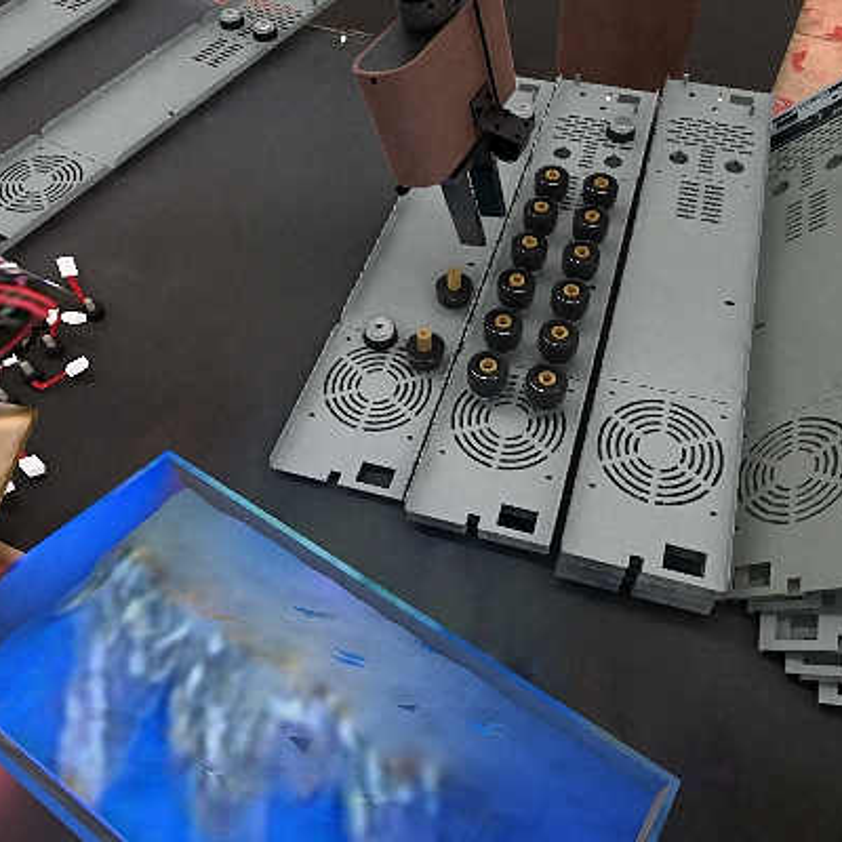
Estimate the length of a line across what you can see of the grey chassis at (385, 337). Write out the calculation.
Real size ≈ 10.3 cm
Opposite edges: (341, 321), (452, 362)
Size in pixels = √((452 − 341)² + (362 − 321)²) = 118 px
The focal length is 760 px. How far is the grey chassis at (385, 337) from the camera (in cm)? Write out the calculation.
Depth = focal length × real size ÷ size in pixels = 760 × 10.3 ÷ 118 = 66.3 cm
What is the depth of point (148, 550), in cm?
46.7
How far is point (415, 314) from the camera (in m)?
0.643
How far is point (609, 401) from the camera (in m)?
0.543
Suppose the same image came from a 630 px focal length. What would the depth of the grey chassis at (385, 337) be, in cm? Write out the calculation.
Depth = focal length × real size ÷ size in pixels = 630 × 10.3 ÷ 118 = 55.0 cm
